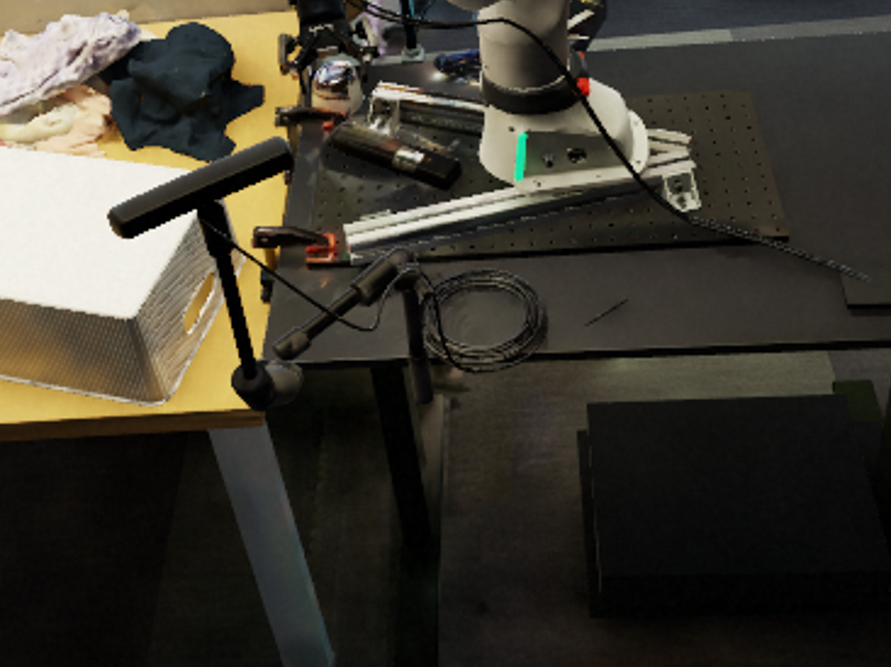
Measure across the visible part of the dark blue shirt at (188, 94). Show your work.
Physical size ≈ 22.1 cm
Edge pixels: (124, 143), (235, 60)
Apparent size = sqrt((235 - 124)^2 + (143 - 60)^2) = 139 px
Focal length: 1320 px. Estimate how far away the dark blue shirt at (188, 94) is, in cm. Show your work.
Distance from the camera = focal length * physical size / apparent size = 1320 * 22.1 / 139 = 209.9 cm
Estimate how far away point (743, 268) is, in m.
1.614
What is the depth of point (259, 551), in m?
1.948
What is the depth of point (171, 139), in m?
2.085
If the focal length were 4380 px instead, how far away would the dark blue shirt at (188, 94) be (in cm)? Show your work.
Distance from the camera = focal length * physical size / apparent size = 4380 * 22.1 / 139 = 696.4 cm
